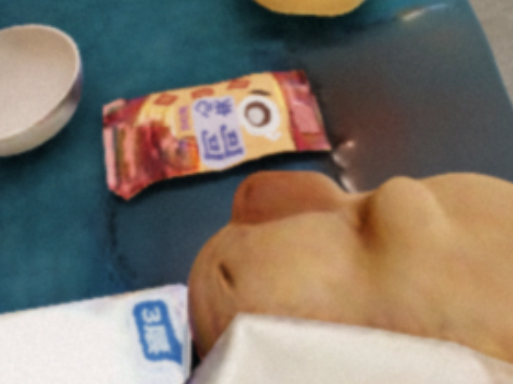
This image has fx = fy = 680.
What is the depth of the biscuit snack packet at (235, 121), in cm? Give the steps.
Physical size ≈ 16.0 cm
Endpoints: (104, 153), (315, 103)
Apparent size = √((315 - 104)² + (153 - 103)²) = 217 px
Depth = focal length · physical size / apparent size = 680 · 16.0 / 217 = 50.1 cm
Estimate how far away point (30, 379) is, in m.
0.341
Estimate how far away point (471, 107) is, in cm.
47.6
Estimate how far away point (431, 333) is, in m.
0.294
